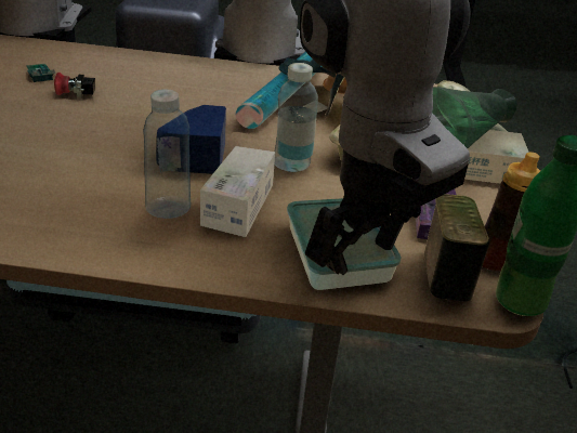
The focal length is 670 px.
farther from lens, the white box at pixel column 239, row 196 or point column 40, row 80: point column 40, row 80
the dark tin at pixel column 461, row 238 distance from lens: 74 centimetres
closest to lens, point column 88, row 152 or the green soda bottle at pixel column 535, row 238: the green soda bottle at pixel column 535, row 238
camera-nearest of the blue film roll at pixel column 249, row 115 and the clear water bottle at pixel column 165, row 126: the clear water bottle
